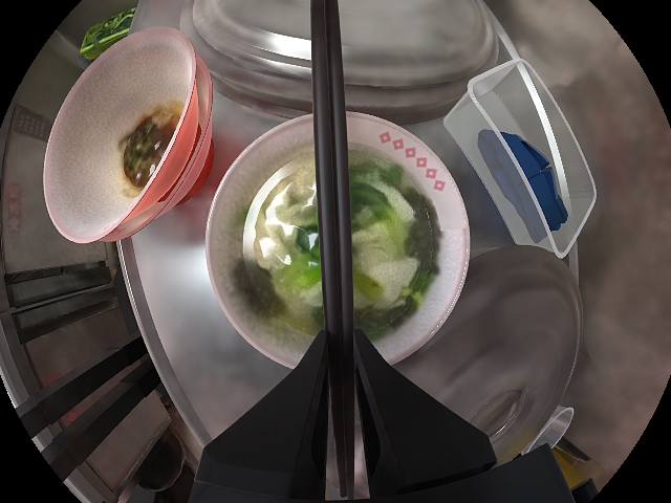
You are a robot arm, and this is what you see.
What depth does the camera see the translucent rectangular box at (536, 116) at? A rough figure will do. Approx. 9in
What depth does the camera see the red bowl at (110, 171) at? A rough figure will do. Approx. 7in
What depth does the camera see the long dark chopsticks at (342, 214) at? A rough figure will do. Approx. 4in
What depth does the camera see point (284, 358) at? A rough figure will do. Approx. 6in
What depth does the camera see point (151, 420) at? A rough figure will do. Approx. 28in
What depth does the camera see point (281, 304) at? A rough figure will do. Approx. 7in
